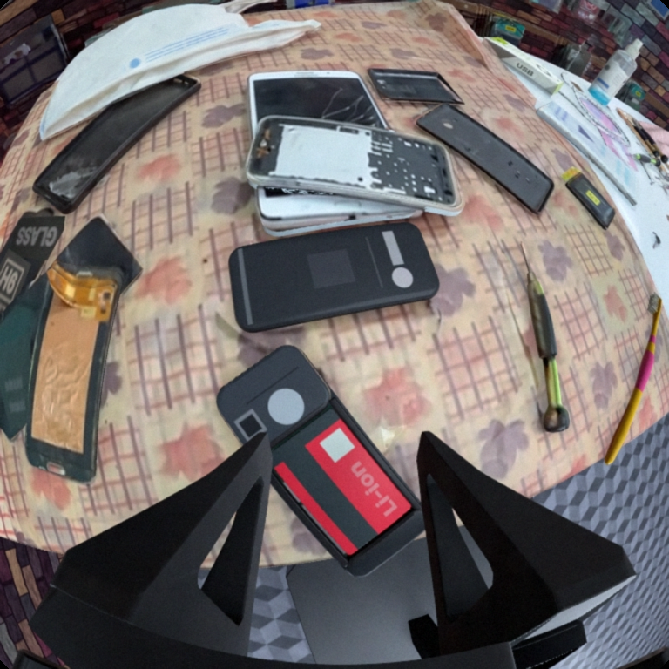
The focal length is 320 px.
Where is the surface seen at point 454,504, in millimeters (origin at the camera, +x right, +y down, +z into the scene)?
(29, 42, 68)

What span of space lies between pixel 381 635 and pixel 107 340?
0.80 m

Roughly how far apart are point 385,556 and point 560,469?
12.9cm

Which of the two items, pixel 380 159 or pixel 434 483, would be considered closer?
pixel 434 483

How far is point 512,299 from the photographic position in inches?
7.52

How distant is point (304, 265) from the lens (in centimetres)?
17.5

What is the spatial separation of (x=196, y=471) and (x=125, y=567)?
0.407 feet

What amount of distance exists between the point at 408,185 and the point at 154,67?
28.9 cm

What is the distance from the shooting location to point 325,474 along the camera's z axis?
139mm

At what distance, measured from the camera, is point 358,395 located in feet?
0.54

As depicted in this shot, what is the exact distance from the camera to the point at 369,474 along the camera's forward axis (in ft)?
0.46

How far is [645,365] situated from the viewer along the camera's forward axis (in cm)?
18.0

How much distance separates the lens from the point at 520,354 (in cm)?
18.1

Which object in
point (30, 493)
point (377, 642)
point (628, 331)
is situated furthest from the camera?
point (377, 642)

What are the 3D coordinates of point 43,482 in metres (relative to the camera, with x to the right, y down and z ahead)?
(-0.185, 0.094, 0.129)

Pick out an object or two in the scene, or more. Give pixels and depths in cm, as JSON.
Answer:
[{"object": "black rounded slab", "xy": [259, 288], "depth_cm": 16.9}, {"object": "white carry bag", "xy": [169, 53], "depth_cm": 21.7}, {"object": "phone display", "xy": [79, 293], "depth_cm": 15.7}, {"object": "black phone case", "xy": [101, 135], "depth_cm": 20.3}]

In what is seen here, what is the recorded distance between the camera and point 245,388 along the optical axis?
0.15m

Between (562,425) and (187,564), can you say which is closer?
(187,564)
